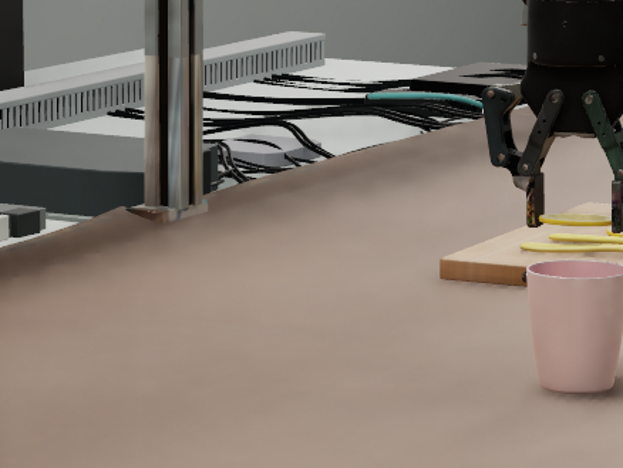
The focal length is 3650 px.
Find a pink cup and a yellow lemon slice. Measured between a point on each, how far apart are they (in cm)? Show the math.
Pink cup: at (569, 350), depth ≈ 261.2 cm
Yellow lemon slice: at (549, 219), depth ≈ 263.8 cm
Gap in the image plane ≈ 9.5 cm
Depth gap = 263.8 - 261.2 = 2.6 cm
Straight-line distance = √(gap in the image plane² + depth gap²) = √(9.5² + 2.6²) = 9.8 cm
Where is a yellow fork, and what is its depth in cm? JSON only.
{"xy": [549, 246], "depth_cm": 309.2}
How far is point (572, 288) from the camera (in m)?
2.60
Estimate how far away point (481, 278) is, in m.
3.05
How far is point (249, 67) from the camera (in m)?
4.38
